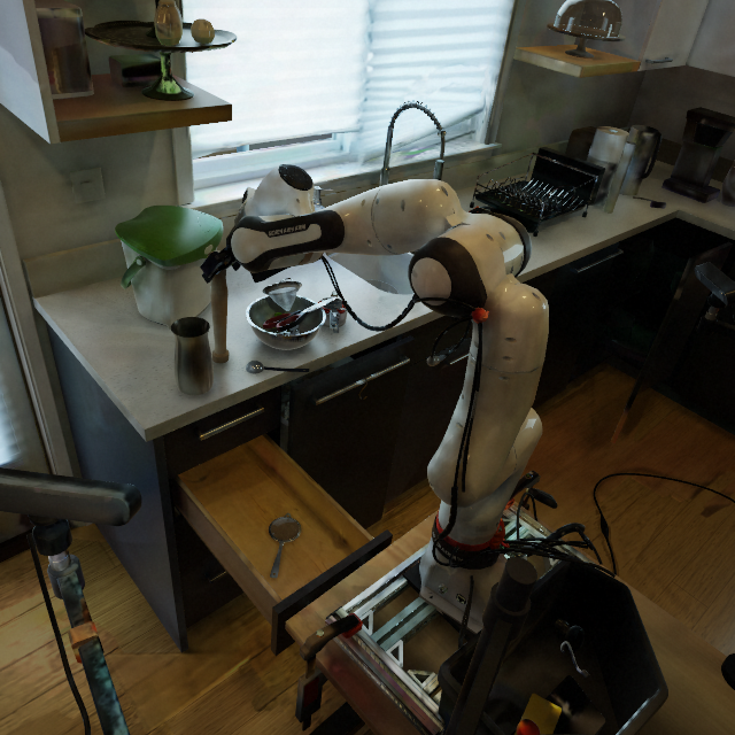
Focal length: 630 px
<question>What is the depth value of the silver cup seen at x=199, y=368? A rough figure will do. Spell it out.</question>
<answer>One hundred thirty-seven centimetres.</answer>
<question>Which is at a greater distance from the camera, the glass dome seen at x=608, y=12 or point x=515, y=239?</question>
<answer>The glass dome seen at x=608, y=12.</answer>
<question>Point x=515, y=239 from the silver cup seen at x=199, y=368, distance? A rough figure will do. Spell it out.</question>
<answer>Seventy-six centimetres.</answer>
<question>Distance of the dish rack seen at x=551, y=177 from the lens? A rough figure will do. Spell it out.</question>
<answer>Two hundred fifty-nine centimetres.</answer>
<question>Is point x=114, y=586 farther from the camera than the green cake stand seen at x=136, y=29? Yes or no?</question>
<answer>Yes.</answer>
